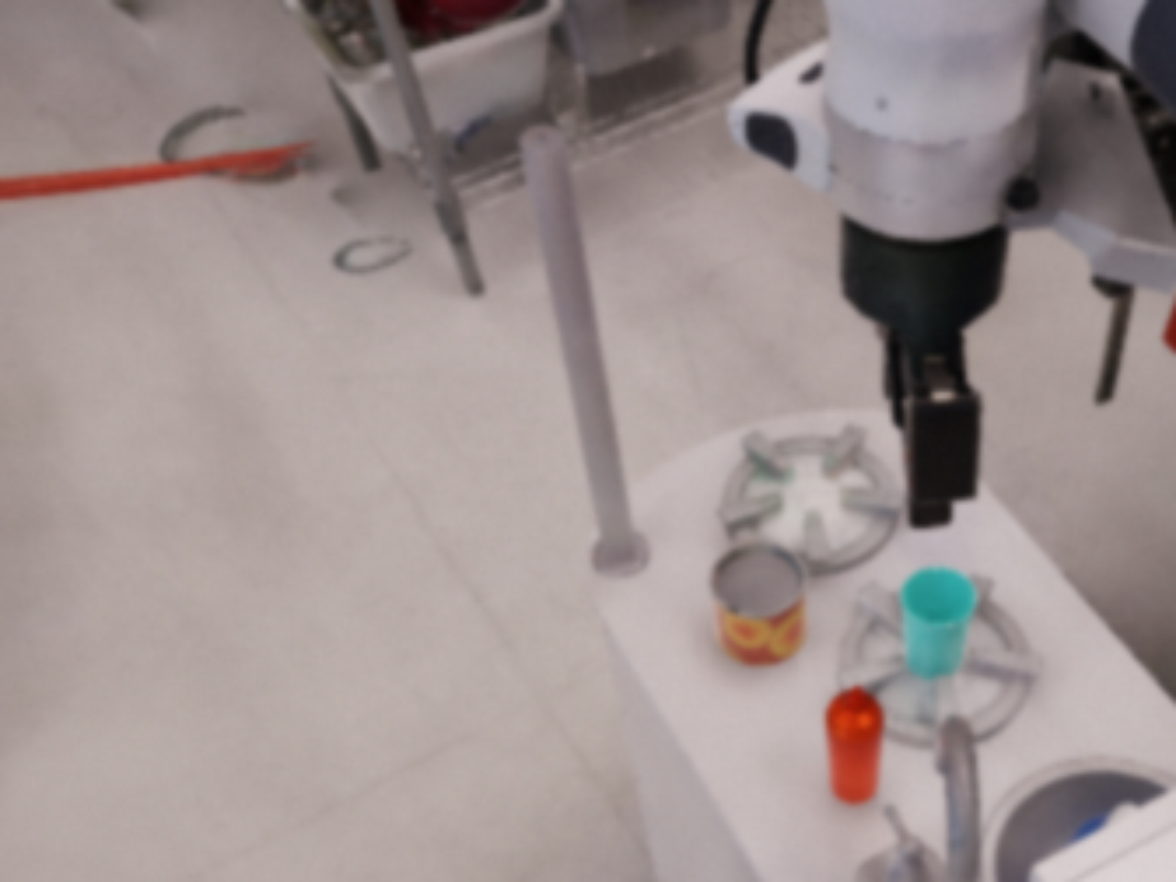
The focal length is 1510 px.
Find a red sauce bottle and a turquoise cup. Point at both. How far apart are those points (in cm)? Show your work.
Red sauce bottle: pixel (862, 761), depth ~ 92.5 cm
Turquoise cup: pixel (943, 614), depth ~ 101.6 cm
Gap across the image ~ 10.6 cm
Depth gap = 101.6 - 92.5 = 9.1 cm
Straight-line distance = sqrt(gap across the image**2 + depth gap**2) = sqrt(10.6**2 + 9.1**2) = 14.0 cm
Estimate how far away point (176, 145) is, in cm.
218.1
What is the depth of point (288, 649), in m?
1.615
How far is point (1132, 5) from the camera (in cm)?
53.7
